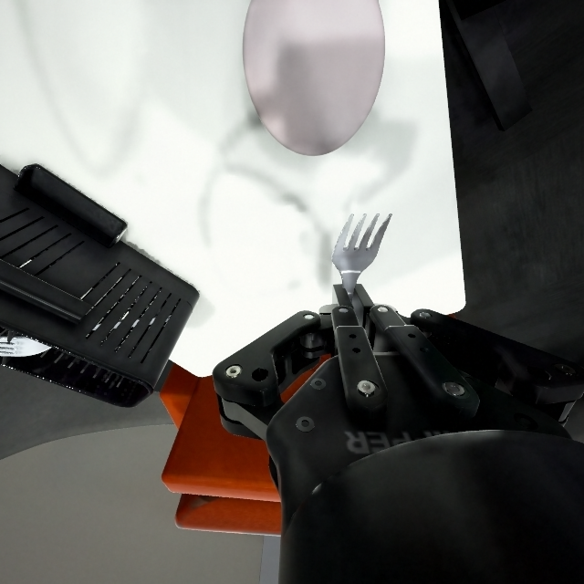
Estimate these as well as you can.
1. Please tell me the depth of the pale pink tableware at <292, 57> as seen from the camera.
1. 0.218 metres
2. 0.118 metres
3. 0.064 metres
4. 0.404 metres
2
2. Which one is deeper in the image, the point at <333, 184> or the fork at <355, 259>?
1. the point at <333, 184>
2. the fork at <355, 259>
1
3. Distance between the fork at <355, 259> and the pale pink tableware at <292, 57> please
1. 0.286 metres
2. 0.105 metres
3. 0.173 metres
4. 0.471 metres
2
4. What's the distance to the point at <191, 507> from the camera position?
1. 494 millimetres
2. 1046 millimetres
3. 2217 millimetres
1
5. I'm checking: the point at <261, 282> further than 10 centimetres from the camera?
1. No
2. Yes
2
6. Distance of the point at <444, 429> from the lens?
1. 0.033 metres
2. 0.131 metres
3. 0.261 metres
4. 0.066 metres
4
